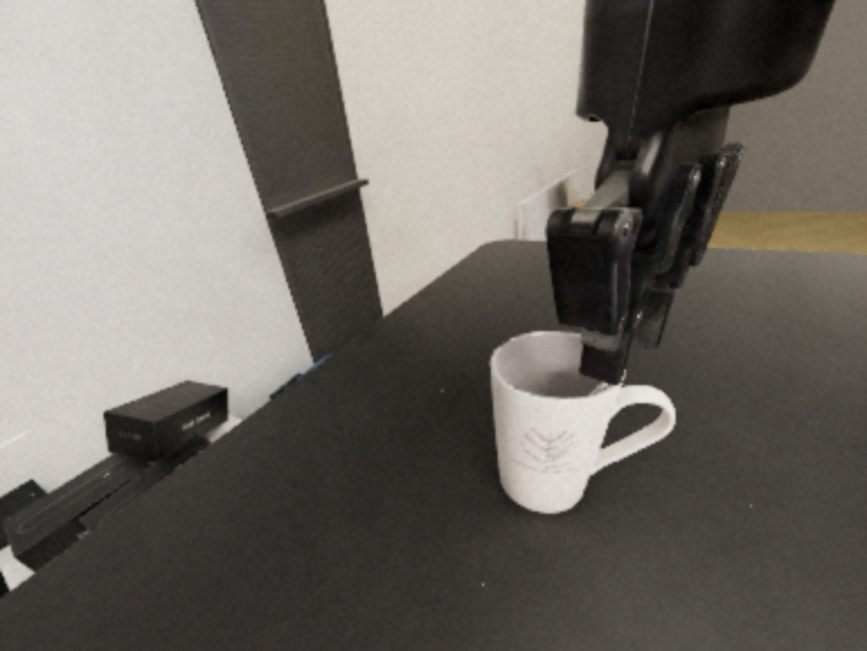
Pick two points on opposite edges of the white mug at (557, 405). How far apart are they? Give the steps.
Actual size ≈ 12.5 cm
Opposite edges: (507, 340), (603, 466)
Apparent size = √((603 - 507)² + (466 - 340)²) = 158 px
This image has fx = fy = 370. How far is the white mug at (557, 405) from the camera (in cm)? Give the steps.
Depth = focal length × actual size / apparent size = 370 × 12.5 / 158 = 29.3 cm
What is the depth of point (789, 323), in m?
0.457
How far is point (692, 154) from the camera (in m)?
0.155
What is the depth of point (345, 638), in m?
0.258
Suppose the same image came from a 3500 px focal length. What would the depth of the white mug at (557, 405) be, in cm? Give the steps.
Depth = focal length × actual size / apparent size = 3500 × 12.5 / 158 = 276.9 cm
